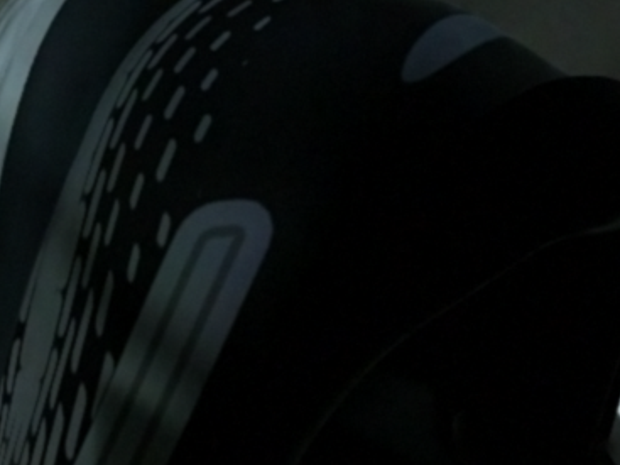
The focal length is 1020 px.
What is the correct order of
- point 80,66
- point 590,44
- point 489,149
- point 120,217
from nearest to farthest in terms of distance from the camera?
point 489,149
point 120,217
point 80,66
point 590,44

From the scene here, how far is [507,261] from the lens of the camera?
0.10 meters

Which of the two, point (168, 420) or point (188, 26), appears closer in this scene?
point (168, 420)

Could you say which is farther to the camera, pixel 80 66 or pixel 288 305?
pixel 80 66

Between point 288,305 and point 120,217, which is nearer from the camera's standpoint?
point 288,305

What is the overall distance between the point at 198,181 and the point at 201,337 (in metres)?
0.02

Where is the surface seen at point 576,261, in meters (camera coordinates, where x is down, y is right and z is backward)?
(0.003, 0.030, -0.117)

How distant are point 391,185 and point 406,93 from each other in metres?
0.01

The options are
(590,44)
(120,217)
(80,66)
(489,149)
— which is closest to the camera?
(489,149)

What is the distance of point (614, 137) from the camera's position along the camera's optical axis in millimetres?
104

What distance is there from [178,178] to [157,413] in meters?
0.03

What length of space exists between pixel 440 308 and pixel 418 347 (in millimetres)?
76

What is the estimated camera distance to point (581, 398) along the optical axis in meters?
0.13

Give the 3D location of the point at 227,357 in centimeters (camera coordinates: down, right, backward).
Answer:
(1.4, -0.9, -11.3)

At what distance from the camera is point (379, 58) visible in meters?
0.12

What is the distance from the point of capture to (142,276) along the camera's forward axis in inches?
4.89

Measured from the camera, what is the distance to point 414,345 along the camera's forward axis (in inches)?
7.14

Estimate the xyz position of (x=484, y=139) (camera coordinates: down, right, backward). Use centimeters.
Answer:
(-0.9, 1.7, -10.3)

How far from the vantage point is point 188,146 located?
4.94 inches

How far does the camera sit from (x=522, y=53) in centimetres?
12.2

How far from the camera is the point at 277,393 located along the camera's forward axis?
4.35 inches

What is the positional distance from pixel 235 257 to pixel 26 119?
57 mm

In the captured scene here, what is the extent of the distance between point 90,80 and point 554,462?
0.09 metres
